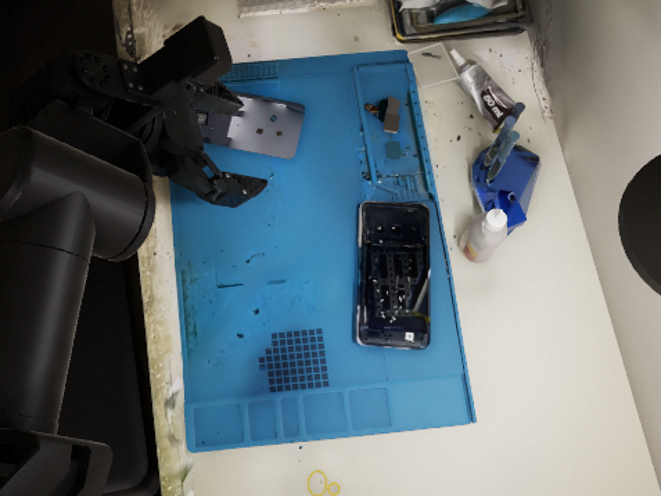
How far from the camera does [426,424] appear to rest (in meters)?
0.859

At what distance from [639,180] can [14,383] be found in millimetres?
427

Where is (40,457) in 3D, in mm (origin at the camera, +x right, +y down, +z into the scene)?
(-188, 136, 541)

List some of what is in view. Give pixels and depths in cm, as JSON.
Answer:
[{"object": "blue silicone repair mat", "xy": [265, 380], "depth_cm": 86.7}, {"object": "white bottle", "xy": [482, 238], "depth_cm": 86.9}, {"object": "silver glue tube", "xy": [495, 97], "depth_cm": 98.8}]

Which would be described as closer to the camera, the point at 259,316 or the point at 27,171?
the point at 27,171

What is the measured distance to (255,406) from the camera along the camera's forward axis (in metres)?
0.857

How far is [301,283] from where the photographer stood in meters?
0.905

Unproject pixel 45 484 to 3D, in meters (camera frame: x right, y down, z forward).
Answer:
(-0.185, 0.153, 0.541)

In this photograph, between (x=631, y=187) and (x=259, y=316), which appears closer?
(x=631, y=187)

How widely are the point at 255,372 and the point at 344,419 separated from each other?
102mm

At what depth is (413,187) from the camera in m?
0.946

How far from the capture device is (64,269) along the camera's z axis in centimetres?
61.4

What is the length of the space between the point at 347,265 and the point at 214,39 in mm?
318

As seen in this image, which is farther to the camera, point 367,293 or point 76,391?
point 76,391

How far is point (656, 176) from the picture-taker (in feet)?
1.637

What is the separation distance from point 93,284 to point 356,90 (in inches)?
24.78

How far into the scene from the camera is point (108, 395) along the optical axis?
1321 millimetres

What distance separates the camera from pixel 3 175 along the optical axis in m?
0.608
